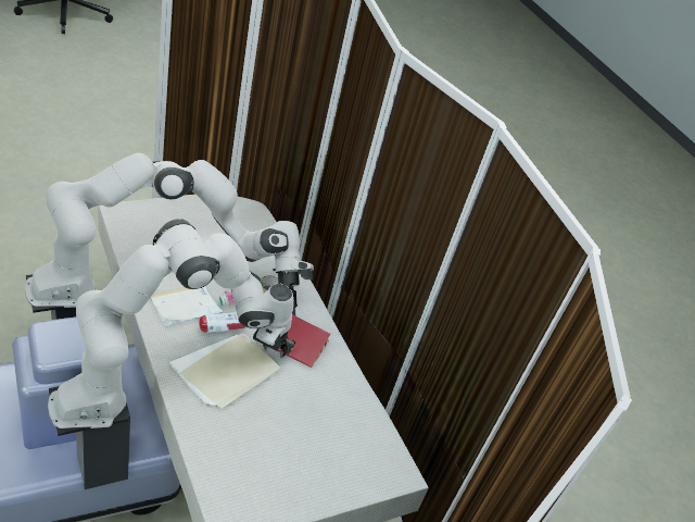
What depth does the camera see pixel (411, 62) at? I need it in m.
2.43 m, roughly.

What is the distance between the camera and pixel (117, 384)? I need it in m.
Estimated at 2.34 m.

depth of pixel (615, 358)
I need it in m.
1.63 m or so.

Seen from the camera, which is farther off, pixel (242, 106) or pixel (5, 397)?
pixel (242, 106)

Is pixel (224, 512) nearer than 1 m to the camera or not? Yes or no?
No.

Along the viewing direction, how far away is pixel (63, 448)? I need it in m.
Roughly 2.68 m from the viewpoint.

